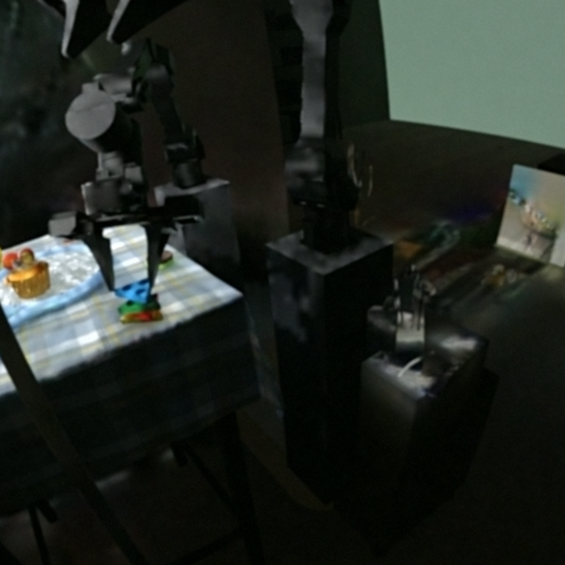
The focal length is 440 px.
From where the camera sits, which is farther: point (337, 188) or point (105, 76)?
point (337, 188)

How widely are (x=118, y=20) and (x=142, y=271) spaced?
1.411ft

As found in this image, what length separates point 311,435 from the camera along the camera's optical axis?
2.587 ft

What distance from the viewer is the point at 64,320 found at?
0.53m

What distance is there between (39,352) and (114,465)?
0.18 m

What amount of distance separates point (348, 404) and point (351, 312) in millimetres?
190

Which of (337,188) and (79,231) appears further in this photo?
(337,188)

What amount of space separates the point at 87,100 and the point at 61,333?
286mm

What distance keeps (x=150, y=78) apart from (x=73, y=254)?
34.0cm

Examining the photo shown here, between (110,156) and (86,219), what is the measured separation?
8.3 centimetres

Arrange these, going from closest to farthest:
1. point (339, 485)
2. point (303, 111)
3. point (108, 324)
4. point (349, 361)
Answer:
point (108, 324) < point (303, 111) < point (349, 361) < point (339, 485)

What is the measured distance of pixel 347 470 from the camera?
839mm

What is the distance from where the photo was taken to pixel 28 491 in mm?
449

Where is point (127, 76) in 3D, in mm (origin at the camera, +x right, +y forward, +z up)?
(-185, 473, 253)

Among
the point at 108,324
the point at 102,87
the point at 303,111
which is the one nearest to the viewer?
the point at 102,87

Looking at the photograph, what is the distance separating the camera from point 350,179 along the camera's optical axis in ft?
1.95

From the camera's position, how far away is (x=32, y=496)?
0.45 metres

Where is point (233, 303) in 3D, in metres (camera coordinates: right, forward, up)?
(-0.061, 0.547, -0.026)

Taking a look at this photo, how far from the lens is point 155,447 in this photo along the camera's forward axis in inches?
21.57

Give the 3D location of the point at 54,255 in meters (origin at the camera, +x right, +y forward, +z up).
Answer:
(-0.401, 0.702, 0.045)

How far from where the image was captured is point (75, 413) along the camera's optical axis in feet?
1.51

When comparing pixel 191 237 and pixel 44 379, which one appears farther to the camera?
pixel 191 237

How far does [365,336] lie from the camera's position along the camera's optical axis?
68.9 cm
